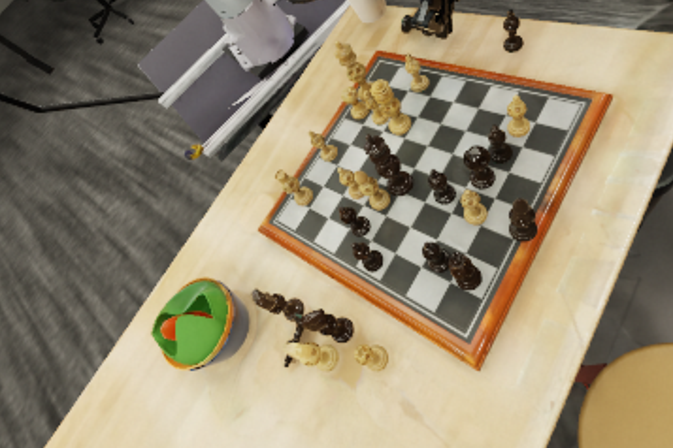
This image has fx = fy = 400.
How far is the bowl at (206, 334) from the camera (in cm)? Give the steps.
Actual size: about 11.8 cm
Edges: (164, 352), (224, 292)
Size in pixels = sqrt((224 - 164)^2 + (352 - 292)^2) = 85 px
Distance = focal length * actual size / size in pixels = 400 * 11.8 / 85 = 55.5 cm
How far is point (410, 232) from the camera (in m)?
0.526
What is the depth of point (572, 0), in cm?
182.5
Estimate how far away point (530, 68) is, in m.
0.589
